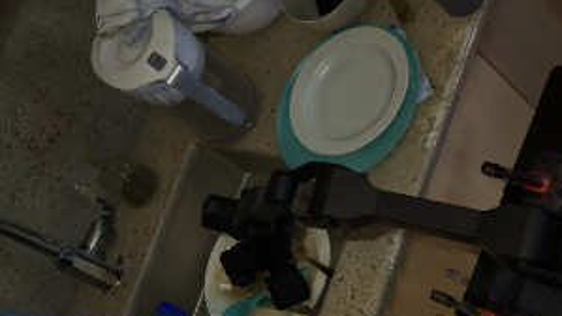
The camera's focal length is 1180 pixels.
Tell me the width of the white plate at (365, 89) in the real world. (in m)
0.22 metres
I'd like the distance from the camera to the white plate at (365, 89). (in m)
1.88 metres
